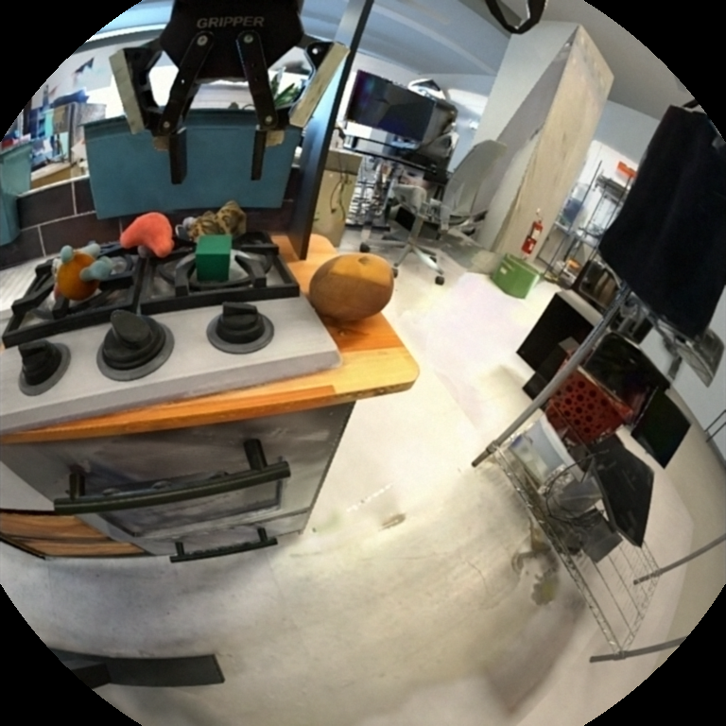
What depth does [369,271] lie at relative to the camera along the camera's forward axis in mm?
225

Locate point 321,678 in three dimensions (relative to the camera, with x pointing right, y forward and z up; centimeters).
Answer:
(-8.7, 35.5, -66.9)

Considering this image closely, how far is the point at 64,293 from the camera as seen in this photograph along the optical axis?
13.3cm

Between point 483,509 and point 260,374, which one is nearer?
point 260,374

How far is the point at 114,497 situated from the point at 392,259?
6.589ft

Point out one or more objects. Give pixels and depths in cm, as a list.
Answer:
- spotted plush toy (226, 224): 24.9 cm
- stove knob (40, 359): 10.5 cm
- oven door (189, 544): 39.7 cm
- green block (217, 269): 21.6 cm
- pinkish-red plush toy (155, 230): 18.4 cm

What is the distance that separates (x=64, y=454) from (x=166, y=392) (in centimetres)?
11.5

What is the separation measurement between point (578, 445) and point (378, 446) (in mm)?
599

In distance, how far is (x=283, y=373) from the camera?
193mm

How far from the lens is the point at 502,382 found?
1254 millimetres

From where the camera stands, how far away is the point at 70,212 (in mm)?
197

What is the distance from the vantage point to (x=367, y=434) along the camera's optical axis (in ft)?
2.863

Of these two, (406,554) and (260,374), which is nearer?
(260,374)

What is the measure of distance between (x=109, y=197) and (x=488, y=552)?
1.074 m

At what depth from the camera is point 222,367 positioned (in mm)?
170

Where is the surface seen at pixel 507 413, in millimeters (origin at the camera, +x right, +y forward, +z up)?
(601, 1108, -211)

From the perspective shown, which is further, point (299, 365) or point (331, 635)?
point (331, 635)

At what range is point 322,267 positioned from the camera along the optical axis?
241 mm
